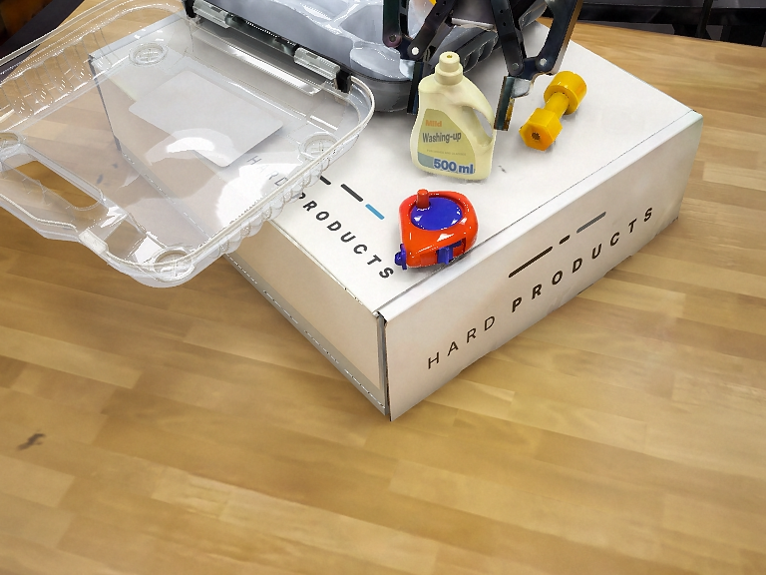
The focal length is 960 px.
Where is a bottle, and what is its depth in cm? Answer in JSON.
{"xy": [453, 152], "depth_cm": 69.9}
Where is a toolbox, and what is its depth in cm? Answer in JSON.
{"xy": [172, 164], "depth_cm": 73.7}
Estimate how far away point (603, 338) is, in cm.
75.1
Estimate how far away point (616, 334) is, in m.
0.753
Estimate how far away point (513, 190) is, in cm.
70.7
